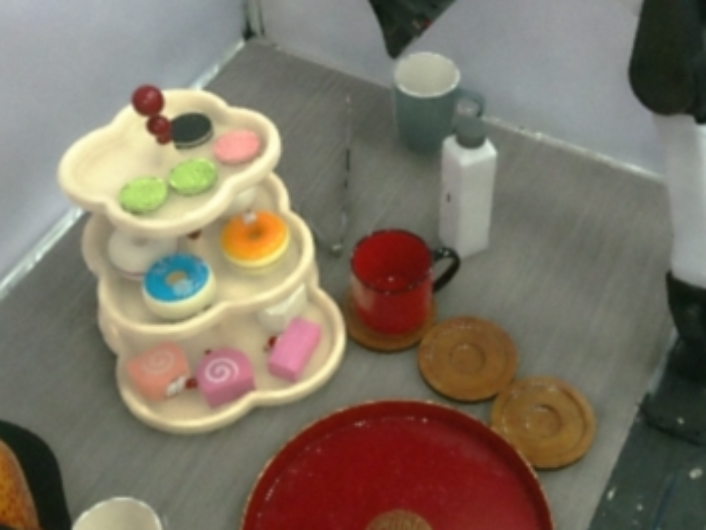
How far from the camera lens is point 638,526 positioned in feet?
3.16

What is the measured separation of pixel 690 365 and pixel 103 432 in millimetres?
627

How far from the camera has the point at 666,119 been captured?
871mm

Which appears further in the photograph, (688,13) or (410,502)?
(410,502)

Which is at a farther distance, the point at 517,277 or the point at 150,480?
the point at 517,277

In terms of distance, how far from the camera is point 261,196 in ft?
3.56

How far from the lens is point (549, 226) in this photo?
1.22 metres

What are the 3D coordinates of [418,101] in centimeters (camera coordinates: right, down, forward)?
(8.1, -19.9, 121.8)

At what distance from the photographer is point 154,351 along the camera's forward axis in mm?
1076

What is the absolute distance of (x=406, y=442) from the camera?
103.4 cm

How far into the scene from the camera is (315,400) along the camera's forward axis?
1.08 meters

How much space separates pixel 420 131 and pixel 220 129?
345 mm

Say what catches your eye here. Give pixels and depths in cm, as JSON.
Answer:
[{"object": "pink round cookie", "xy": [239, 150], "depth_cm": 94.5}, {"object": "grey blue mug", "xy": [414, 111], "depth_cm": 123.3}, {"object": "green macaron", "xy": [144, 200], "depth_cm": 90.8}, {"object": "red mug", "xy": [402, 307], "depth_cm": 106.5}, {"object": "dark red round tray", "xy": [380, 502], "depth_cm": 99.2}]

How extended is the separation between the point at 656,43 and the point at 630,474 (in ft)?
1.45

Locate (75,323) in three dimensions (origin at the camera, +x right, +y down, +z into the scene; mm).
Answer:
(-314, 67, 1154)

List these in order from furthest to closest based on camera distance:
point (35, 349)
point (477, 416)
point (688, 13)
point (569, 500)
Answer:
point (35, 349) > point (477, 416) > point (569, 500) > point (688, 13)

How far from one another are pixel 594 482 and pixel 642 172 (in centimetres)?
49.6

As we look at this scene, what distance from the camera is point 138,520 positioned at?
930 millimetres
